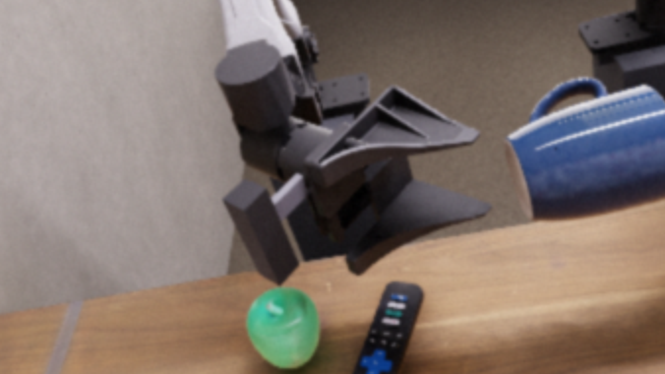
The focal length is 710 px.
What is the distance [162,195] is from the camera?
1711mm

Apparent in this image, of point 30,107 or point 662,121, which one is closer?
point 662,121

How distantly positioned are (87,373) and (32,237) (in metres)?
0.47

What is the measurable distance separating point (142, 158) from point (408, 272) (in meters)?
1.03

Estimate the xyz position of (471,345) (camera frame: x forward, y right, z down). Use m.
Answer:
(0.686, 0.130, 0.149)

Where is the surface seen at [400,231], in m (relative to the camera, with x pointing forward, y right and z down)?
(0.581, 0.055, 0.035)

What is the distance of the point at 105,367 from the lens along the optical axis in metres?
0.78

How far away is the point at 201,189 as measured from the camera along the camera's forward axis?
1.98m

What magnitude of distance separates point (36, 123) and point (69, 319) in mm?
519

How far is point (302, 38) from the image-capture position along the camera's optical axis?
895mm

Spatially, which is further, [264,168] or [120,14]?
[120,14]

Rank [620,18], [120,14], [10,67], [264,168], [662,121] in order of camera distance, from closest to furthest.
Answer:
[662,121] < [264,168] < [620,18] < [10,67] < [120,14]

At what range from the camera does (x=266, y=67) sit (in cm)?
56.0

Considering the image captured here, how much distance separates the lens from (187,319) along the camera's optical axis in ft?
2.62

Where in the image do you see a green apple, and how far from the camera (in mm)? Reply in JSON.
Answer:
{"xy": [274, 317], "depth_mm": 680}

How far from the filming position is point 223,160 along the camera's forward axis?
7.247 feet

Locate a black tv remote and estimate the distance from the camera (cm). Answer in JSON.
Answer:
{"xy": [382, 361], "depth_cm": 67.1}

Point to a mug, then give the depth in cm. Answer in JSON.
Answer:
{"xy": [618, 166], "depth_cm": 48.3}

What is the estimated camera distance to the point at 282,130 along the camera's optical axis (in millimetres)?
603

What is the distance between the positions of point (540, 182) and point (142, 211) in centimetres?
124.0
